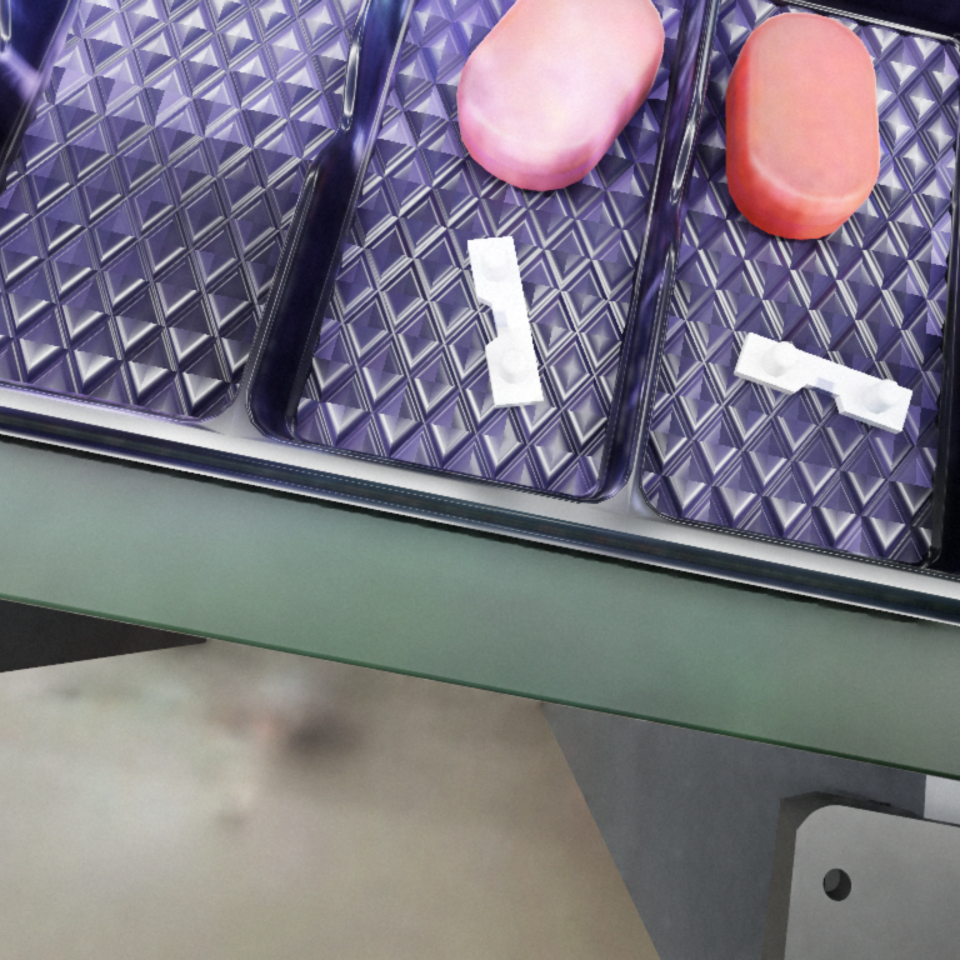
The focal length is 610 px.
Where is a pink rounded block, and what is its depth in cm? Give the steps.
Pixel: (538, 65)
Edge pixels: (493, 28), (624, 127)
Size in pixels = sqrt((624 - 493)**2 + (127 - 28)**2) = 164 px
Real size ~ 3.7 cm
Depth = focal length * real size / size in pixels = 610 * 3.7 / 164 = 13.8 cm
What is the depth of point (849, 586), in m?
0.121
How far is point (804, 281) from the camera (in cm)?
14.9
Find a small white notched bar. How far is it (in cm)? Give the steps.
Pixel: (486, 264)
Edge pixels: (490, 238), (519, 406)
Size in pixels = sqrt((519 - 490)**2 + (406 - 238)**2) = 170 px
Real size ~ 4.1 cm
Depth = focal length * real size / size in pixels = 610 * 4.1 / 170 = 14.7 cm
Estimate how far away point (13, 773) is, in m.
0.804
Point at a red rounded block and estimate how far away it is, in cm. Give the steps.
Pixel: (795, 159)
Edge pixels: (803, 12), (803, 238)
Size in pixels = 238 - 12 = 226 px
Real size ~ 5.6 cm
Depth = focal length * real size / size in pixels = 610 * 5.6 / 226 = 15.1 cm
